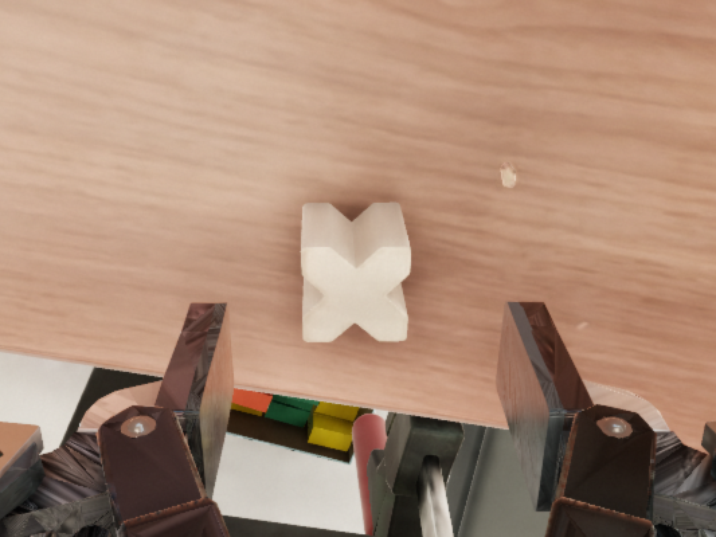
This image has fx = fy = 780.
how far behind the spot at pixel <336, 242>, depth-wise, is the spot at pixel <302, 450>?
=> 91.1 cm.
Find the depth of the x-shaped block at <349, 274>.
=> 16.9 cm.
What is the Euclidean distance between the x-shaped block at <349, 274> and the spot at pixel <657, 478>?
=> 7.8 cm.
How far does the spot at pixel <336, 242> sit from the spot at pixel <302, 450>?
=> 94.9 cm.
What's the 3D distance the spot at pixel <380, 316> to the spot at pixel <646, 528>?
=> 9.1 cm.
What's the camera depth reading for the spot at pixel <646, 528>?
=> 9.0 cm.
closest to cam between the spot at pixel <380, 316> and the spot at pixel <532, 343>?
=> The spot at pixel <532, 343>.
